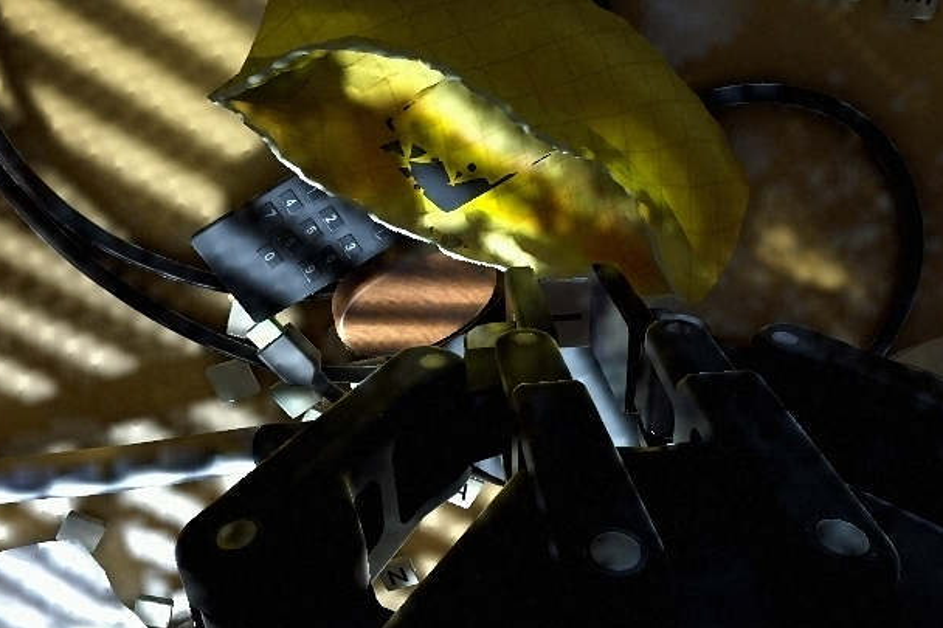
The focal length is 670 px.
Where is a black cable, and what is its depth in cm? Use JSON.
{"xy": [287, 357], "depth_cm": 28.4}
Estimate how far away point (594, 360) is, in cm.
27.2
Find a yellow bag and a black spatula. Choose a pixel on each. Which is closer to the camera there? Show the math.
Yellow bag: pixel (628, 185), depth ≈ 25.7 cm
Black spatula: pixel (81, 464), depth ≈ 29.0 cm
Depths: 25.7 < 29.0
Answer: yellow bag
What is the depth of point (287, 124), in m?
0.23
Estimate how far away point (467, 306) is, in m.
0.29
